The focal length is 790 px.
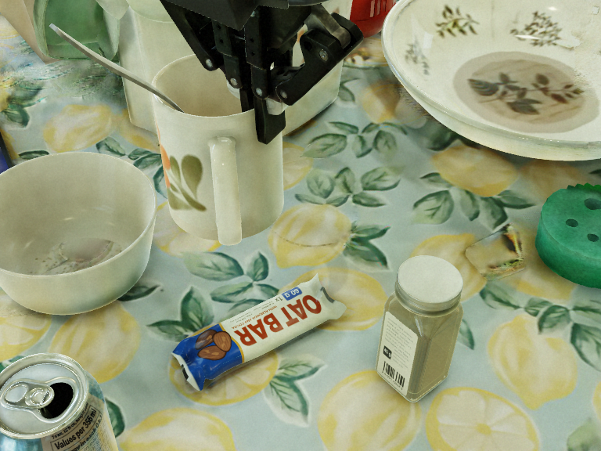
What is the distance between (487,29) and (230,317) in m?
0.50

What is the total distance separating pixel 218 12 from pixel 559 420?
0.40m

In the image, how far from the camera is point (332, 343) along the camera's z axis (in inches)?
24.02

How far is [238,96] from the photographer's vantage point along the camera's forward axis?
0.49 meters

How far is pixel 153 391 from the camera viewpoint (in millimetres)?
576

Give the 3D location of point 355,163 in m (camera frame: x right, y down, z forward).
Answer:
(0.054, -0.061, 0.769)

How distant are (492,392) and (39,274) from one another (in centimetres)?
37.1

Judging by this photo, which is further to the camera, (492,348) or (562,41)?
(562,41)

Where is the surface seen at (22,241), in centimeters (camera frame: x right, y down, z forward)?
(-23.5, 1.4, 66.8)

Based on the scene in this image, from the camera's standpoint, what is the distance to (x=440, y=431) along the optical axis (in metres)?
0.56

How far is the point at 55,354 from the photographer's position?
44.7 centimetres

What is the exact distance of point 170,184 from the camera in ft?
1.73

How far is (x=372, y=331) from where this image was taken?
0.62 meters

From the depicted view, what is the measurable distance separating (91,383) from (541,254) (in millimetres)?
403

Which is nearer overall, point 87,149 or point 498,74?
point 87,149

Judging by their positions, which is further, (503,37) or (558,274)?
(503,37)

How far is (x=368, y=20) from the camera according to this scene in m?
0.91
